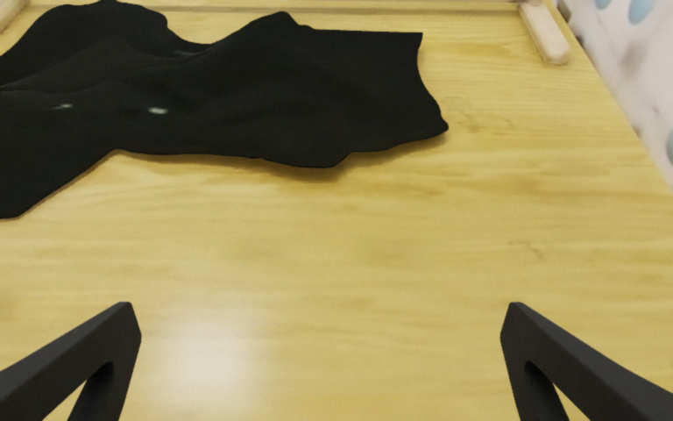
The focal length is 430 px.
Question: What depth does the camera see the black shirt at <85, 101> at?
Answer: ~0.335m.

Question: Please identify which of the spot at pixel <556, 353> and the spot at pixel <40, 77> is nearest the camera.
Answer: The spot at pixel <556, 353>.

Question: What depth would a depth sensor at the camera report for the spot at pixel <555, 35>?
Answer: ~0.435m.

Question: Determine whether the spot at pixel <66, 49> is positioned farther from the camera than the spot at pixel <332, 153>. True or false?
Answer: True.

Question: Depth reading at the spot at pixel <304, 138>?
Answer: ~0.331m.

